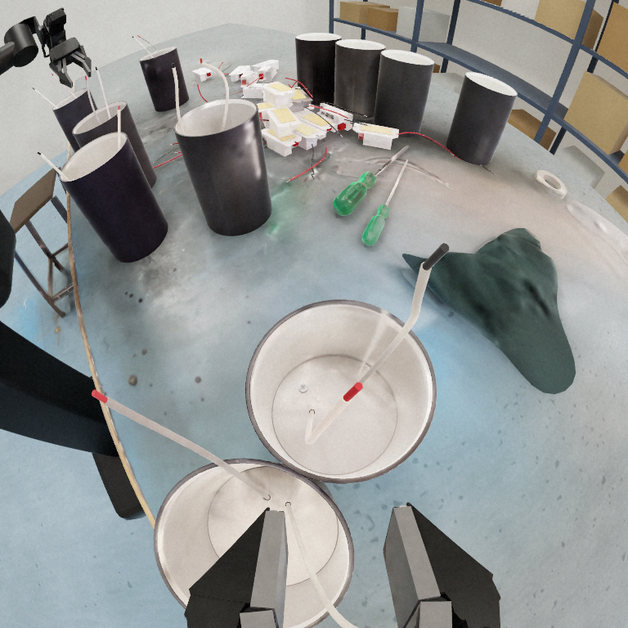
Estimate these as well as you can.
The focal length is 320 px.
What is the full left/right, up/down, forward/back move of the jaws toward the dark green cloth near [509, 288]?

Right 24 centimeters; up 5 centimeters; forward 28 centimeters

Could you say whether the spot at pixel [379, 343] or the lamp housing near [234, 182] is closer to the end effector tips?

The spot at pixel [379, 343]

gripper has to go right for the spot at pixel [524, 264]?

Yes

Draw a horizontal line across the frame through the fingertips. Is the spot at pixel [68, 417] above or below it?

Above

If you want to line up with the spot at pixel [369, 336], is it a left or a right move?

Right

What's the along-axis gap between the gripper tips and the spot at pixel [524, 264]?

31 centimeters

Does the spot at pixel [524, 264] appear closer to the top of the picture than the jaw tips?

Yes

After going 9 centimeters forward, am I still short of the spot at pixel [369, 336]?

Yes

